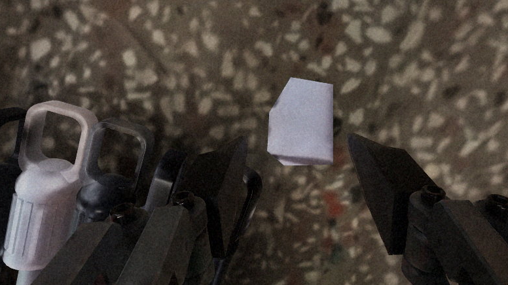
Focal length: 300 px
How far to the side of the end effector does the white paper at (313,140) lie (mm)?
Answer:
Should be 9 millimetres to the right.
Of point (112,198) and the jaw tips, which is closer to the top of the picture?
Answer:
The jaw tips are nearer the top of the picture than point (112,198).
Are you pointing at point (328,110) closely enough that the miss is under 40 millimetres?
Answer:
Yep.
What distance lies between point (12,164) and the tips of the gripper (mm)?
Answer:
Approximately 152 millimetres.
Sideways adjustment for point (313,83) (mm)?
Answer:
It comes to 9 millimetres to the right.
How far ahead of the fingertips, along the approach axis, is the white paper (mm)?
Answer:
15 millimetres forward.
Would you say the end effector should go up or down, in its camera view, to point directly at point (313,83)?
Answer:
It has to go up to point at point (313,83).
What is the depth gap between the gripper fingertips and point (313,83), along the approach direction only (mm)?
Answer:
Estimated 21 millimetres.
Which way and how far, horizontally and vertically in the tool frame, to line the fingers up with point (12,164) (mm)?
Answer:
The alignment correction needed for point (12,164) in the gripper frame is 150 millimetres to the left and 20 millimetres down.
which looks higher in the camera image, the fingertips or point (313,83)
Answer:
Point (313,83) is higher in the camera image.
